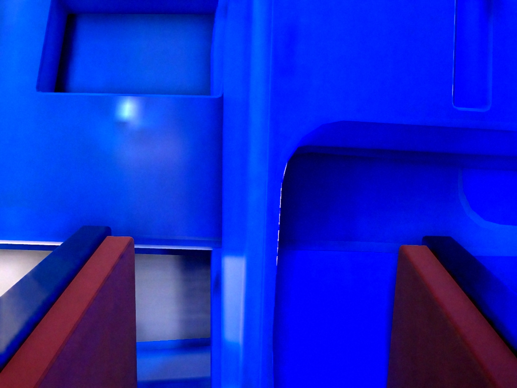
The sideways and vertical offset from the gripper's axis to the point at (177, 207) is 0.5 inches left and 0.4 inches up.
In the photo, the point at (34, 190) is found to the left of the gripper.
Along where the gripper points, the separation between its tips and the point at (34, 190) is 0.7 inches.
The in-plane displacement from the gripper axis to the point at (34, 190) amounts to 1.3 inches left and 0.5 inches up.
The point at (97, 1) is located 2.2 inches from the end effector's fingertips.
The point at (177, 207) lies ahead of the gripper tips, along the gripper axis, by 0.7 inches.
